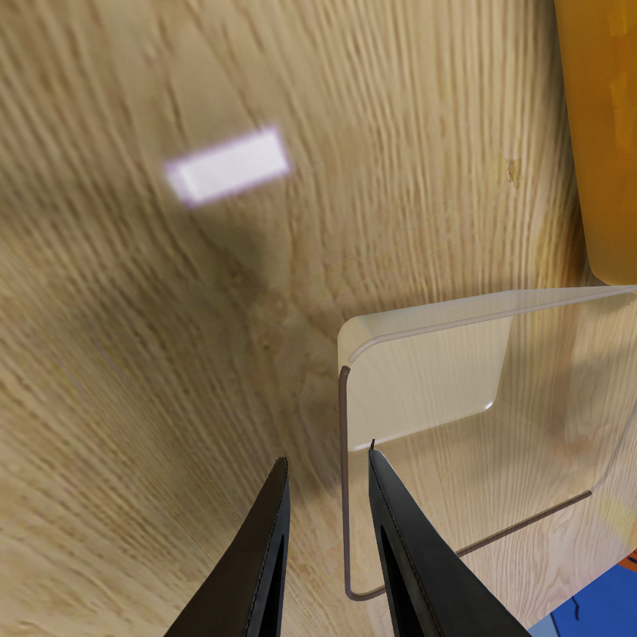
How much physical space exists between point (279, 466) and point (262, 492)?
0.47 inches

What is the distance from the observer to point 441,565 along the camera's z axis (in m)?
0.05

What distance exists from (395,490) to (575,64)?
16.6cm

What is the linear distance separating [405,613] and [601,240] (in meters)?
0.18

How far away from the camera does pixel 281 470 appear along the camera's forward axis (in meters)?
0.09

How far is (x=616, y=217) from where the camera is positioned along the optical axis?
0.387 feet

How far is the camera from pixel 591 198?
0.12 metres

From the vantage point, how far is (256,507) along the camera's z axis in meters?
0.07

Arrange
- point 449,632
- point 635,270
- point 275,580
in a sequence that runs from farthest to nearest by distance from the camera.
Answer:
1. point 635,270
2. point 275,580
3. point 449,632

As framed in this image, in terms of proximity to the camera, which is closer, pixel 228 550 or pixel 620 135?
pixel 228 550

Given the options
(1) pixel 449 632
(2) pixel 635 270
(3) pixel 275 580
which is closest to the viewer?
(1) pixel 449 632

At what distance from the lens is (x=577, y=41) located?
9.0cm

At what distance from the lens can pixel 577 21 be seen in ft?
0.28

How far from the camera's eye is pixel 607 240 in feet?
0.42

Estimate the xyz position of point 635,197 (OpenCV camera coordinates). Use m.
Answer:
(0.131, -0.053, 0.107)

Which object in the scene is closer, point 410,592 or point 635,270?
point 410,592

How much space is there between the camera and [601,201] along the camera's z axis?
0.391 feet

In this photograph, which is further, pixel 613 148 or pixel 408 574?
pixel 613 148

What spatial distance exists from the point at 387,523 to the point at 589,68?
0.17 metres

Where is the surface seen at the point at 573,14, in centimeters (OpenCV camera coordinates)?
(9.1, -11.1, 8.6)

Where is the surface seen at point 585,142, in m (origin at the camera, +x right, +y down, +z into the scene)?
(0.115, -0.078, 0.109)

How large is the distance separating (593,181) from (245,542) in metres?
0.19
